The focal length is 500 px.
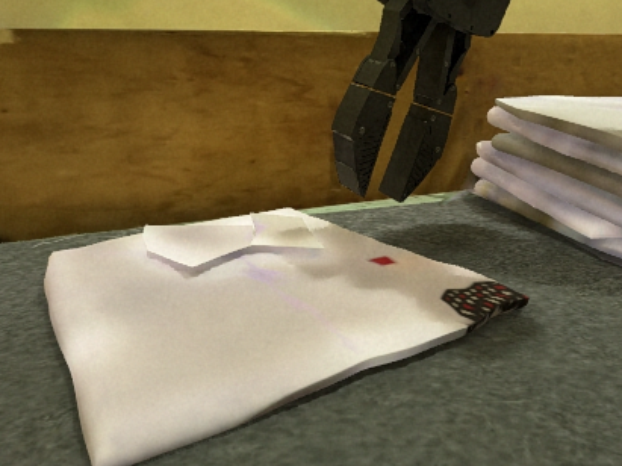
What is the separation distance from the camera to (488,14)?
34.1 centimetres

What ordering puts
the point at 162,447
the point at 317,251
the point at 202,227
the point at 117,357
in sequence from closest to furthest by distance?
the point at 162,447, the point at 117,357, the point at 317,251, the point at 202,227

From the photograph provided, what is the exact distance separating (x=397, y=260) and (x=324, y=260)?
0.052 m

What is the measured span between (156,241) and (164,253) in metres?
0.030

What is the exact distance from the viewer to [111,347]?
255 mm

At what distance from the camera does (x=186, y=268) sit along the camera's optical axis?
0.344 metres

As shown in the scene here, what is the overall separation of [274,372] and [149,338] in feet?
0.250

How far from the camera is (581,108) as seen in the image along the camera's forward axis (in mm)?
483

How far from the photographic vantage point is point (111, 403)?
0.695 feet

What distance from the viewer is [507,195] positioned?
20.46 inches

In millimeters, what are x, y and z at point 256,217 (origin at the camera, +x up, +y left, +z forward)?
(14, 47, 439)

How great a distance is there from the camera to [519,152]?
0.490 m

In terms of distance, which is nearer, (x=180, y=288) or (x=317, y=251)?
(x=180, y=288)

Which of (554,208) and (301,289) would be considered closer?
(301,289)

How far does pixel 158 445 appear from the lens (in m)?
0.196

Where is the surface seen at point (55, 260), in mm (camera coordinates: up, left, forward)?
(-20, 183, 367)

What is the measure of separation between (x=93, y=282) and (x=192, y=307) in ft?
0.260
